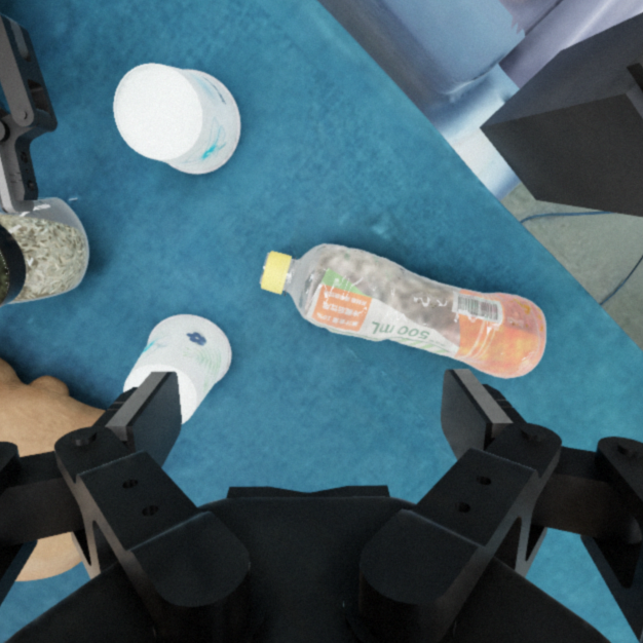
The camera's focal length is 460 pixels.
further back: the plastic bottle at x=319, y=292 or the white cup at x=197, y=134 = the plastic bottle
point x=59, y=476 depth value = 9.9 cm
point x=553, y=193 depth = 61.9 cm
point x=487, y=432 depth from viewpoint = 11.3 cm
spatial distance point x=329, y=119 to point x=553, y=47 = 49.6 cm
